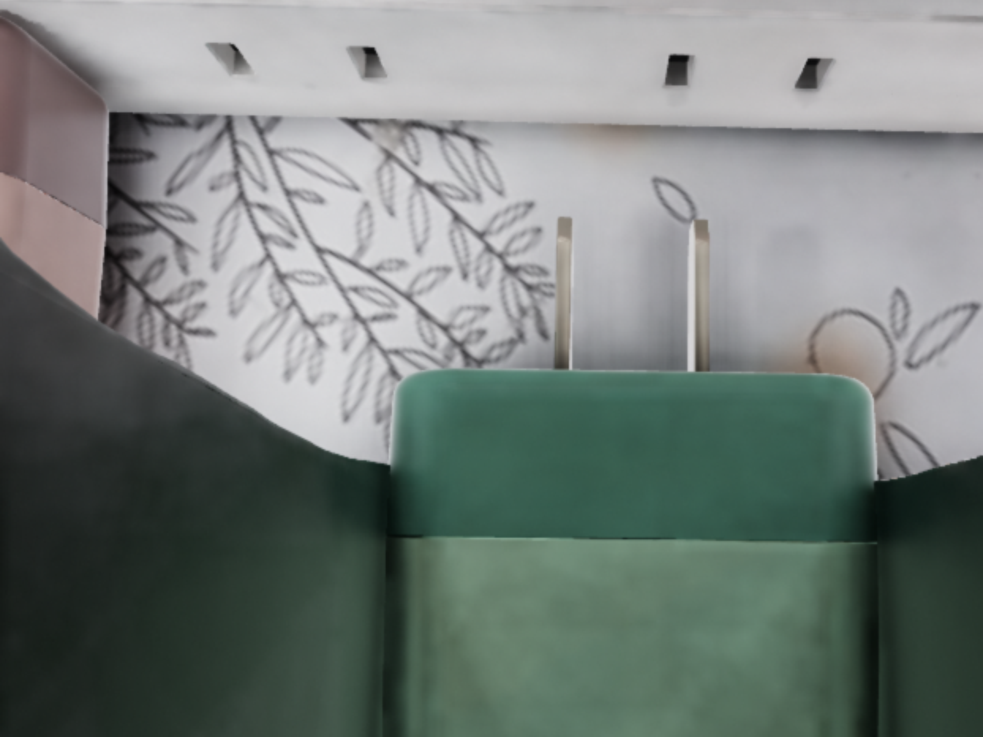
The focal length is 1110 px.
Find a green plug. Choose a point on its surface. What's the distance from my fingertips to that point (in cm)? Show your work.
Where the fingertips would meet: at (628, 472), depth ≈ 10.7 cm
Green plug: at (670, 630), depth ≈ 8.8 cm
Ahead = object depth - fingertip depth = 8.8 - 10.7 = -1.9 cm
Right of the fingertips ≈ 0.3 cm
Down from the fingertips ≈ 1.1 cm
Total distance = sqrt(ahead^2 + right^2 + down^2) = sqrt((-1.9)^2 + 0.3^2 + 1.1^2) = 2.2 cm
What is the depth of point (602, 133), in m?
0.121
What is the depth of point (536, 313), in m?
0.119
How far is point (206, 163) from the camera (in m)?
0.119
